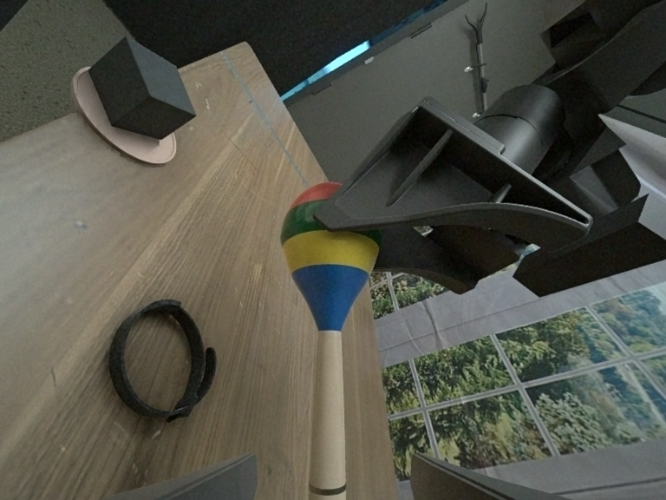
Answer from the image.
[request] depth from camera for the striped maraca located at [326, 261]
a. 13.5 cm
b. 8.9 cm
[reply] a.
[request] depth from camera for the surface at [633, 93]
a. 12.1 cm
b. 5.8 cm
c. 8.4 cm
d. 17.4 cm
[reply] d.
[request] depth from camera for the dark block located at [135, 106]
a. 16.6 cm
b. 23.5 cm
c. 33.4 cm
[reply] b.
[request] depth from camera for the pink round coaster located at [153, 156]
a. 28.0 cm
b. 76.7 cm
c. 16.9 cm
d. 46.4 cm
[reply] a.
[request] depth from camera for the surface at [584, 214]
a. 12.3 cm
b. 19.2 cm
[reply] a.
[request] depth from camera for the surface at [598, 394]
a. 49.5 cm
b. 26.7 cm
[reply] a.
